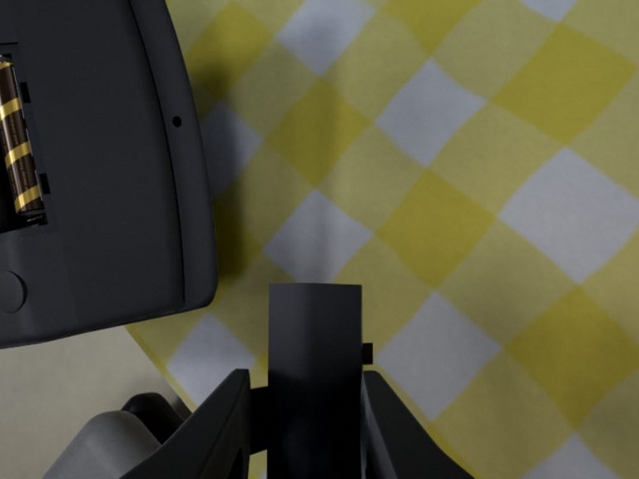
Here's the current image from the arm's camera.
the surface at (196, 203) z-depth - 0.182 metres
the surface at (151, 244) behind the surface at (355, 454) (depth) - 0.062 metres
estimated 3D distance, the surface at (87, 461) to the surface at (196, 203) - 0.628 metres
